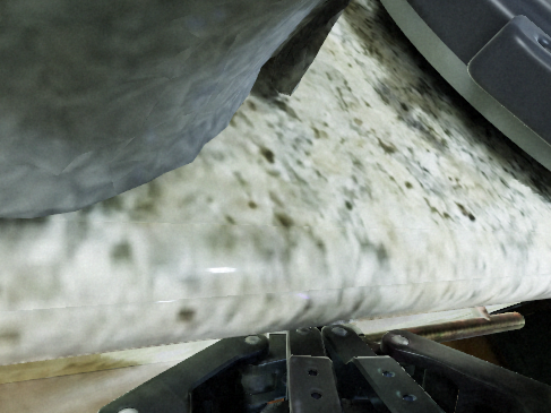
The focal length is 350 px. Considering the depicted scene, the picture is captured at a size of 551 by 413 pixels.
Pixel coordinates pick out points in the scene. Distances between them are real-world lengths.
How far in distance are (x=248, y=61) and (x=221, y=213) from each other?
35mm

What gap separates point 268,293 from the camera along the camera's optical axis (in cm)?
8.7

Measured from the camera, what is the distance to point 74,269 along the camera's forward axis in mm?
64

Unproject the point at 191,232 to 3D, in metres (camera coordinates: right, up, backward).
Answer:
(-0.020, -0.006, -0.080)

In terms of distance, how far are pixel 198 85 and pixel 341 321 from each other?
0.080 m

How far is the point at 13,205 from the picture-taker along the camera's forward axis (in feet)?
0.194

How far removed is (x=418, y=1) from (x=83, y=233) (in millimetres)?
180

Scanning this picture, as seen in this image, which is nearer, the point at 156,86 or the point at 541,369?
the point at 156,86

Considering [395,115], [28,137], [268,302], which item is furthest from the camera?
[395,115]

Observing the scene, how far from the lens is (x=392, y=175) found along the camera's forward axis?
0.134 metres

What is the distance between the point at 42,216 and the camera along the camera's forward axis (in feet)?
0.215

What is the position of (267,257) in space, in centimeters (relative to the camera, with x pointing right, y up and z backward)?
(-0.3, -1.3, -8.8)

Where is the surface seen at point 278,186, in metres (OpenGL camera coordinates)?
(0.000, 0.005, -0.103)

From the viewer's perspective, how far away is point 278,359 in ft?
0.360

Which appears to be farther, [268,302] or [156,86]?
[268,302]

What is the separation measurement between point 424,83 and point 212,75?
156 millimetres

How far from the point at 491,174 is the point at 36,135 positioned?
0.175 m

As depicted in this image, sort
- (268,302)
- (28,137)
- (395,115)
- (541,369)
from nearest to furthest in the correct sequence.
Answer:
(28,137) → (268,302) → (395,115) → (541,369)

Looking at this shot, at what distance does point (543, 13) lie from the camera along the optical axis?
157 millimetres

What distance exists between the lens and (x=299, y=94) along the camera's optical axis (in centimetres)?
13.7

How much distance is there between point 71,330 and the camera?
0.063 meters

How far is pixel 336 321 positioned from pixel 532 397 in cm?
4.9
